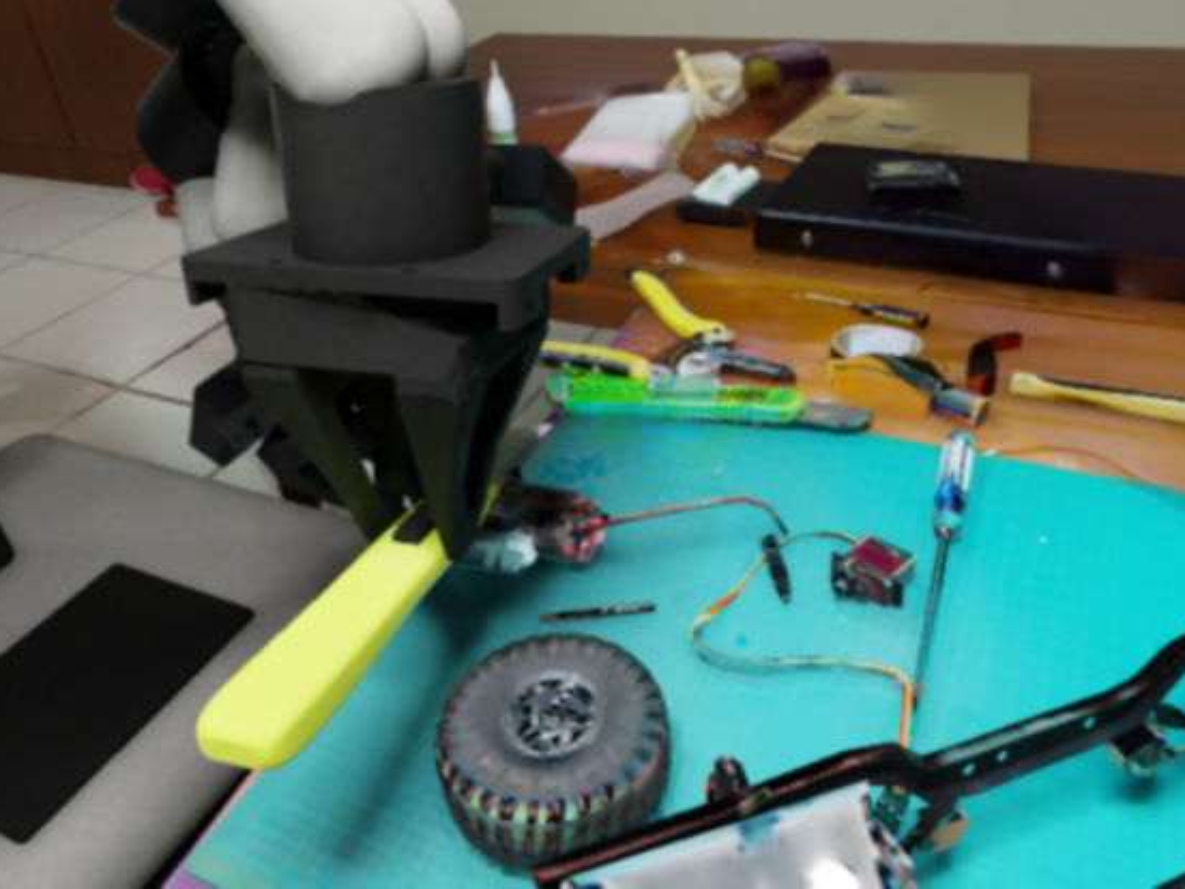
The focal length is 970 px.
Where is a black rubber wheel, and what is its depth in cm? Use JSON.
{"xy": [591, 756], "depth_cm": 29.3}
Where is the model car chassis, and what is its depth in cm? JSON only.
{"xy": [806, 849], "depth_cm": 23.0}
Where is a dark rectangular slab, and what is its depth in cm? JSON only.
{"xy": [1104, 211], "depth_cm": 62.7}
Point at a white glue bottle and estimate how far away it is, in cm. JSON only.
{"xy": [496, 95], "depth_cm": 87.4}
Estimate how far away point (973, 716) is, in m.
0.329
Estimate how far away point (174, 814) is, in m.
0.628
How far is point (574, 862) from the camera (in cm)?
22.9
